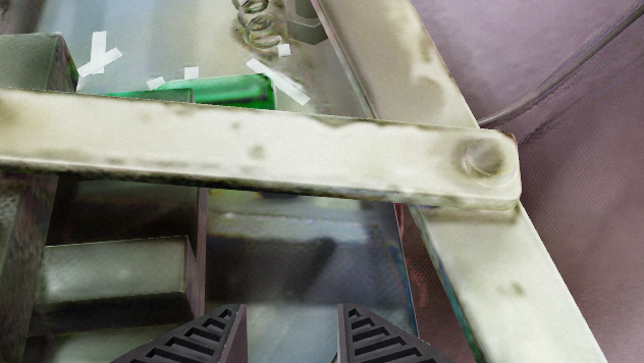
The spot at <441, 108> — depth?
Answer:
0.151 meters.
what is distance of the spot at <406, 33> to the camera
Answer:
0.163 meters.
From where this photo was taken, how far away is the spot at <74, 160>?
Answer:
0.129 meters.
